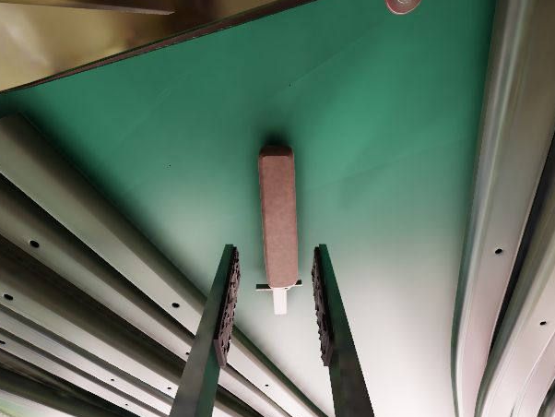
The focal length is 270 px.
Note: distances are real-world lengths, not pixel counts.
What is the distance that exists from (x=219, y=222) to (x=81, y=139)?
84mm

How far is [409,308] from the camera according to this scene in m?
0.216

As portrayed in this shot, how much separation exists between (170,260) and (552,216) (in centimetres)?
22.0

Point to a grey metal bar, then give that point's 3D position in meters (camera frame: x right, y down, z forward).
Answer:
(66, 187), at (-0.108, -0.010, 0.139)

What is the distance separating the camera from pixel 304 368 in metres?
0.276

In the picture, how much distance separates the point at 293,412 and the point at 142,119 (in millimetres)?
335

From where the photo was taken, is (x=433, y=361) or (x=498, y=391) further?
(x=433, y=361)

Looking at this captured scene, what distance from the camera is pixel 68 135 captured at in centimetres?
14.0

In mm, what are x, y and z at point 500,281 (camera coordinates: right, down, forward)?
(146, 48, 172)

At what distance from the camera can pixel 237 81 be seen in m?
0.124

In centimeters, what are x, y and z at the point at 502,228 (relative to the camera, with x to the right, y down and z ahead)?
(12.6, 1.1, 14.8)

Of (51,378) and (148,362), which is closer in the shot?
(148,362)

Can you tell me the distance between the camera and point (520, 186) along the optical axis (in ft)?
0.436

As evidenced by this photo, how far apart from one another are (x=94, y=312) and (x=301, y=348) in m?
0.176

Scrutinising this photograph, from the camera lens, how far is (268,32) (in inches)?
4.47

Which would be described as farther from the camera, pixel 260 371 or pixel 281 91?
pixel 260 371

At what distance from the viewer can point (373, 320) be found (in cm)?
22.6

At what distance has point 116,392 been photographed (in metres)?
0.280
